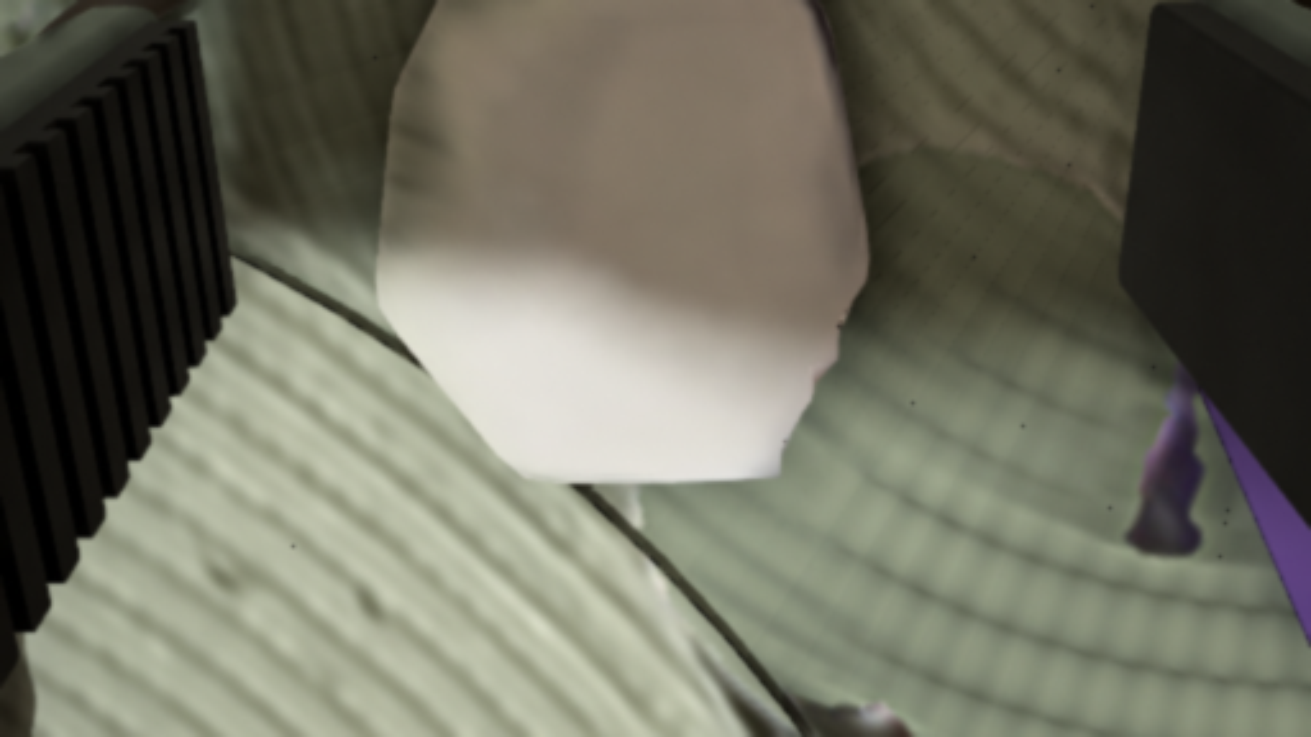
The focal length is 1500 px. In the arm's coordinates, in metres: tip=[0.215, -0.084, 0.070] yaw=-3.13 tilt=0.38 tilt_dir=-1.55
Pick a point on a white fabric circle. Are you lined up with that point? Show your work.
White fabric circle: at (541, 190)
Where the gripper would land: (669, 159)
Gap right in the picture ≈ -0.012 m
Gap up in the picture ≈ -0.002 m
Picture right, in the arm's axes = (cos(yaw), sin(yaw)) = (cos(-3.13), sin(-3.13)) = (-1.000, -0.012)
Picture up, in the arm's axes = (-sin(yaw), cos(yaw)) = (0.012, -1.000)
Move = gap right × picture right + gap up × picture up = -0.012 × (-1.000, -0.012) + (-0.002) × (0.012, -1.000) = (0.012, 0.002) m
Target = tip + move = (0.215, -0.084) + (0.012, 0.002) = (0.227, -0.082) m
Distance to move = √(0.012² + 0.002²) = 0.012 m
Lined up (within 0.02 m)? 0.012 < 0.02, so yes
